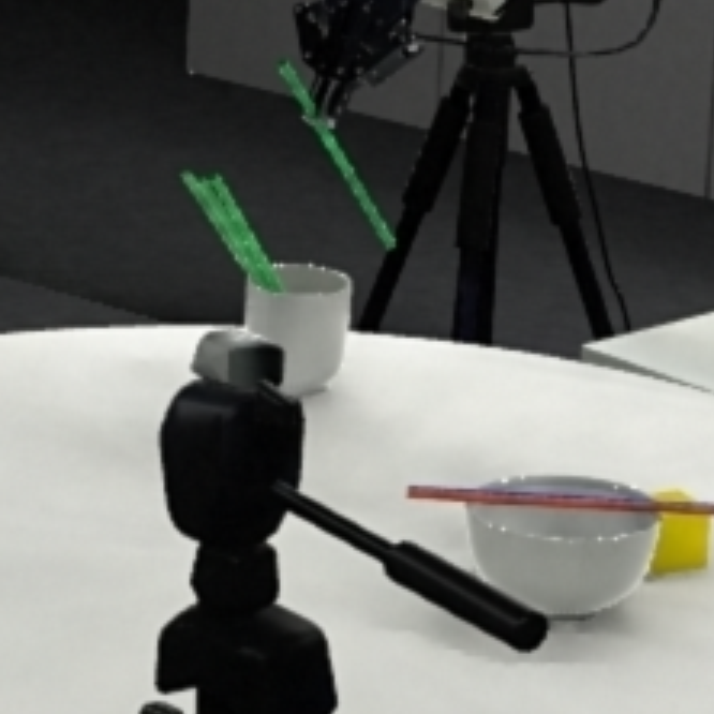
Which of point (x=410, y=352) and point (x=184, y=442) is at the front, depth-wise?
point (x=184, y=442)
Guess how far point (x=548, y=609) is from the lens.
13.4 feet
depth from camera for point (x=4, y=712)
12.7 feet
Which of these is closer to the viewer: point (x=329, y=429) or point (x=439, y=596)?
point (x=439, y=596)
Camera distance of point (x=683, y=709)?
12.9 feet
